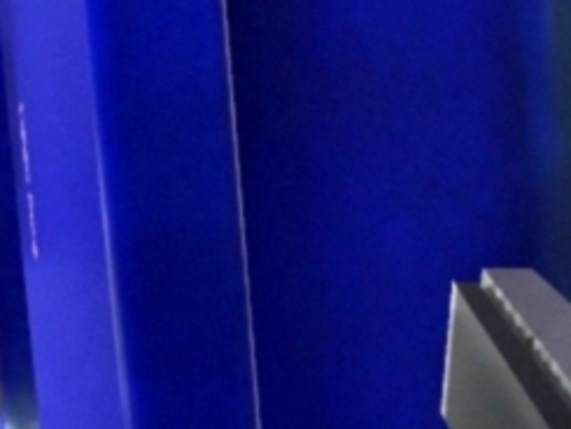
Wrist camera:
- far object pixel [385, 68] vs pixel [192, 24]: pixel [385, 68]
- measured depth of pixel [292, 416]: 123 millimetres
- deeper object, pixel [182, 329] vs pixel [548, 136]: pixel [548, 136]
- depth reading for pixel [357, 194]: 127 millimetres
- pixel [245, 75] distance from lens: 121 millimetres
